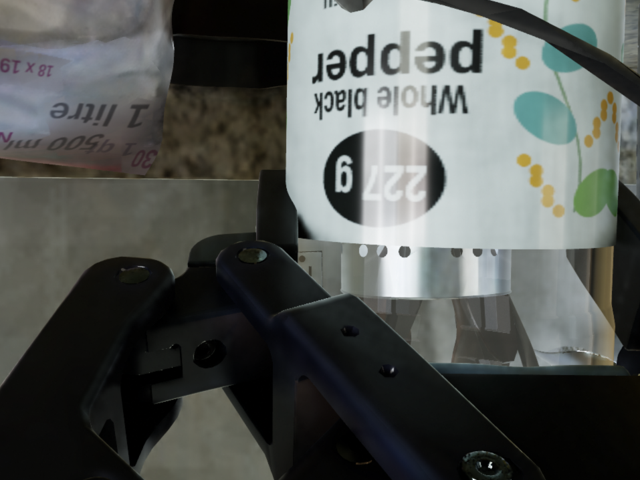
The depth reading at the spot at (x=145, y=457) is 11.4 cm.
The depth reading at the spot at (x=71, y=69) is 32.0 cm.
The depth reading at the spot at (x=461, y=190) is 12.2 cm.
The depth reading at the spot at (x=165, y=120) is 53.4 cm.
